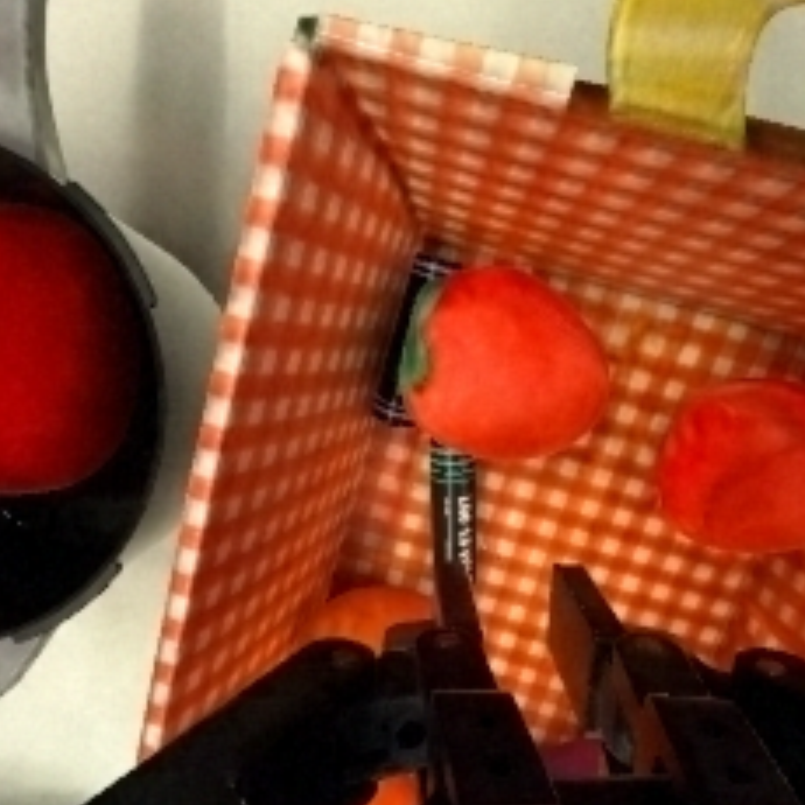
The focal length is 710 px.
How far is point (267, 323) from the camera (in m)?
0.14
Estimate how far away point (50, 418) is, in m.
0.18
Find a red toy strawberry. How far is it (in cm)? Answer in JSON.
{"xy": [512, 334], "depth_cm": 16.6}
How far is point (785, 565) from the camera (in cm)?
21.2
